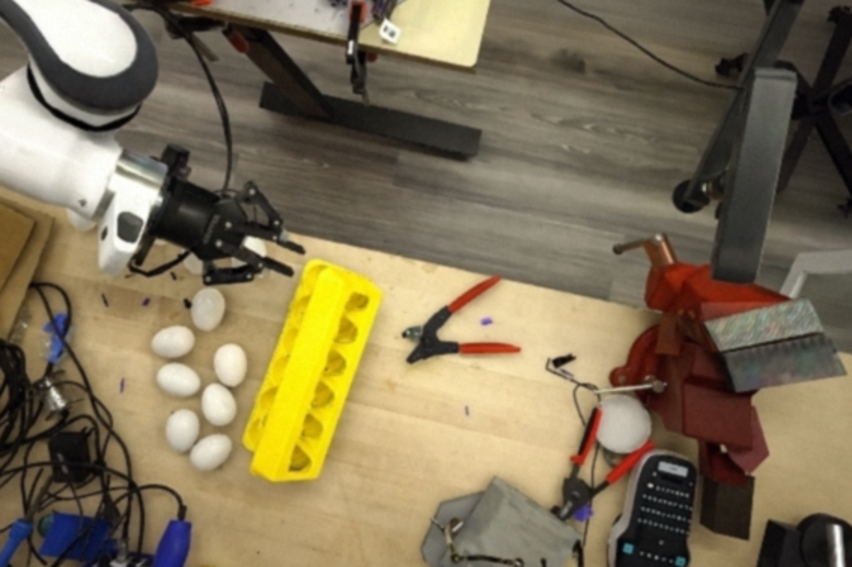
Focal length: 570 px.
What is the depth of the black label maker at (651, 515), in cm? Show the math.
Physical size: about 9.0 cm
Edge pixels: (623, 513), (692, 520)
Size in the image = sqrt((692 - 623)^2 + (520 - 513)^2) = 69 px
Depth = focal length * physical size / size in the image = 570 * 9.0 / 69 = 74.3 cm
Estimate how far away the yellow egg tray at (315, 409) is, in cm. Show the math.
Physical size: about 28.9 cm
Edge pixels: (271, 481), (346, 269)
Size in the image = sqrt((346 - 271)^2 + (481 - 269)^2) = 225 px
Depth = focal length * physical size / size in the image = 570 * 28.9 / 225 = 73.2 cm
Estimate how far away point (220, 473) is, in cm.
87.0
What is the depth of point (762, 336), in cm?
66.2
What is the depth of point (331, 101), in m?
1.708
